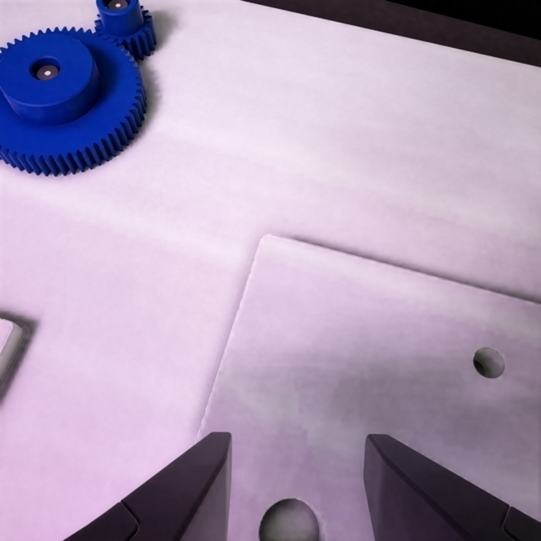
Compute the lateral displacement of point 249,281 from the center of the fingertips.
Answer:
0.011 m to the left
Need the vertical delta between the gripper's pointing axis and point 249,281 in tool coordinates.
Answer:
0.025 m up
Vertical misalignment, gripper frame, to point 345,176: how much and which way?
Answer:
0.057 m up
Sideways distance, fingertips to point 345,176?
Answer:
0.023 m to the right
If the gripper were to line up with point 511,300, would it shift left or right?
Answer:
Right
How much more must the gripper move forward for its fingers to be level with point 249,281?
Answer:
0.060 m
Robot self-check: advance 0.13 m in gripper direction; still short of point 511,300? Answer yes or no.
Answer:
No
